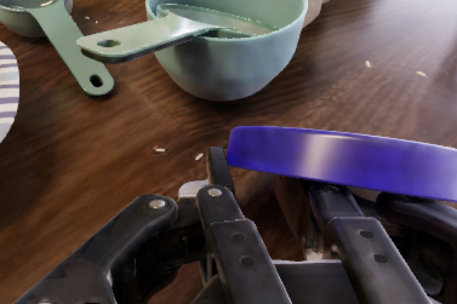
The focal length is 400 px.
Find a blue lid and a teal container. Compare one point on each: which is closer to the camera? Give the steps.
Blue lid: pixel (406, 178), depth ≈ 11.4 cm
Teal container: pixel (274, 0), depth ≈ 25.6 cm
Comparison: 11.4 < 25.6
Answer: blue lid
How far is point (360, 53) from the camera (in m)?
0.286
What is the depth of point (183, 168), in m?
0.215
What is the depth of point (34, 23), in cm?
29.0
